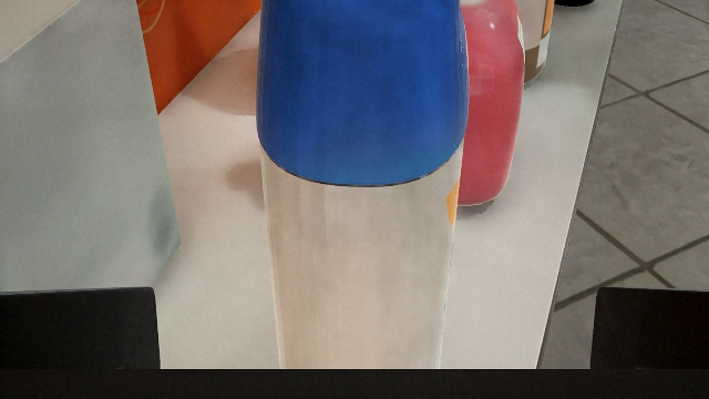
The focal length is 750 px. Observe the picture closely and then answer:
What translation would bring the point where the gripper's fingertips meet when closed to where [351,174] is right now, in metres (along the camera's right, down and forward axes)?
(-0.004, -0.023, 0.009)

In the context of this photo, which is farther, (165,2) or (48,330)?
(165,2)

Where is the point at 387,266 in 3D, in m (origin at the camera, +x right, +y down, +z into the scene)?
(0.006, 0.011, 0.129)

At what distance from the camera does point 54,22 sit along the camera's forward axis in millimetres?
179

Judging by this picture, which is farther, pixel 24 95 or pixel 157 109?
pixel 157 109

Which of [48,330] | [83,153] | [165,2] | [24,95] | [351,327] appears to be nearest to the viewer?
[48,330]

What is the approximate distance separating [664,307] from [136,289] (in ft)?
0.213

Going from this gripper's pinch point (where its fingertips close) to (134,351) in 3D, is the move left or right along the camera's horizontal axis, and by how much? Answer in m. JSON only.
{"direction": "left", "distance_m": 0.032}

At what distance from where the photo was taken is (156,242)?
0.251m

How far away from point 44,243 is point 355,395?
177mm

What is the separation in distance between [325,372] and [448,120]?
0.316ft

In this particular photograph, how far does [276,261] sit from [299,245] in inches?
0.45

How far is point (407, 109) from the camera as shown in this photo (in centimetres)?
11.5

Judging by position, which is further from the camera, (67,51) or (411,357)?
(67,51)

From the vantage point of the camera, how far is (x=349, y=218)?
12.4 centimetres

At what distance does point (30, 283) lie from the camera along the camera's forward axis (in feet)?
0.601

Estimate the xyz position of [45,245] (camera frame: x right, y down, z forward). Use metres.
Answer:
(-0.077, 0.011, 0.188)

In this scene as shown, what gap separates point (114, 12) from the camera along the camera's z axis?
0.672ft

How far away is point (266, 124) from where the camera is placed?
0.408ft

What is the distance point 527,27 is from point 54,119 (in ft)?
0.730

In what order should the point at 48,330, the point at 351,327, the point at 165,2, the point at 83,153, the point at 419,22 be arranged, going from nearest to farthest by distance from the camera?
the point at 48,330 < the point at 419,22 < the point at 351,327 < the point at 83,153 < the point at 165,2

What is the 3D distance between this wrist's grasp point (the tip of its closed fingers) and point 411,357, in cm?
3.9

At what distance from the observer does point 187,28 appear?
36.0 cm

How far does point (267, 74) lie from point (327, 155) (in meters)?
0.016

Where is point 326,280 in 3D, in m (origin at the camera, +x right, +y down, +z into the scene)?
(-0.005, 0.014, 0.132)

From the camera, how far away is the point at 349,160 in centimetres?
11.8

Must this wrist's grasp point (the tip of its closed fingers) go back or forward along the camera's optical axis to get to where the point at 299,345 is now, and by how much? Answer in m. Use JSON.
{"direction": "forward", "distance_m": 0.036}
